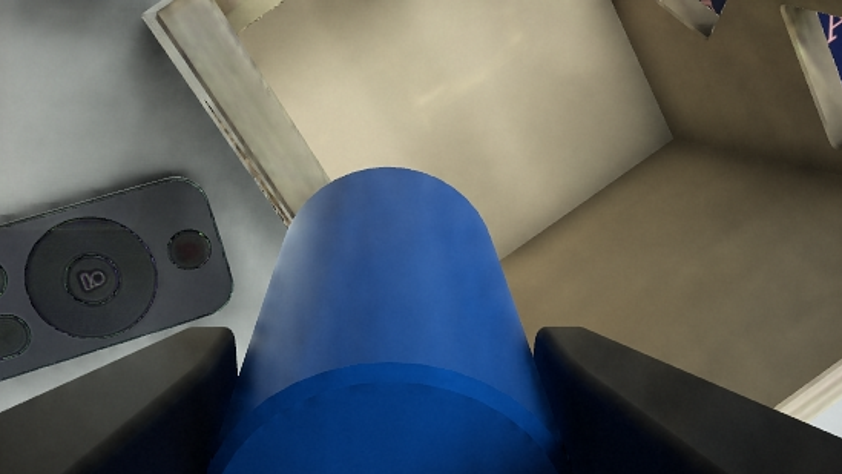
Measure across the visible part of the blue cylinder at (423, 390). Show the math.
Real size ≈ 2.4 cm
Edges: (233, 390), (544, 390)
Apparent size = 544 − 233 = 311 px
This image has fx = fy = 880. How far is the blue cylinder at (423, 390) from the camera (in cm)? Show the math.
Depth = focal length × real size ÷ apparent size = 880 × 2.4 ÷ 311 = 6.8 cm
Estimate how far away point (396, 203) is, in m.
0.098
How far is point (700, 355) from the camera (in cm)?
21.0
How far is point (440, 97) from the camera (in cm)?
28.5
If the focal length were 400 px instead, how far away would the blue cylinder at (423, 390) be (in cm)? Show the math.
Depth = focal length × real size ÷ apparent size = 400 × 2.4 ÷ 311 = 3.1 cm
